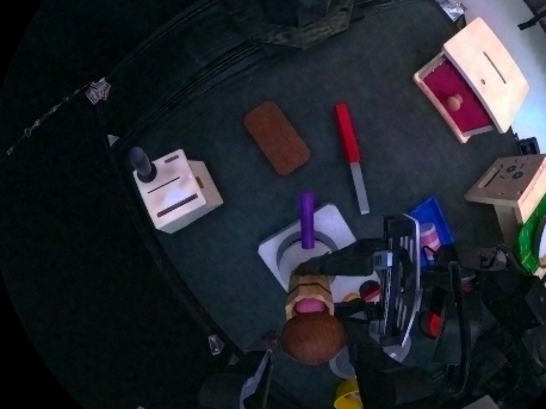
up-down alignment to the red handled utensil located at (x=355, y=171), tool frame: up by 12.4 cm
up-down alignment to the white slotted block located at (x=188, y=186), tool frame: up by 10.3 cm
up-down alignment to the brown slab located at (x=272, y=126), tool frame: up by 18.9 cm
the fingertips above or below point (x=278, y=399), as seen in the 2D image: above
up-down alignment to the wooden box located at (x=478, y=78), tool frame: up by 25.0 cm
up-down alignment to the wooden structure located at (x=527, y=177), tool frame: up by 11.5 cm
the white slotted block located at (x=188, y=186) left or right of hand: left
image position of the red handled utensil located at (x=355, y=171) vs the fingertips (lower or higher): higher
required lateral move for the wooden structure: right
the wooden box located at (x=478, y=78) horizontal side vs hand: right
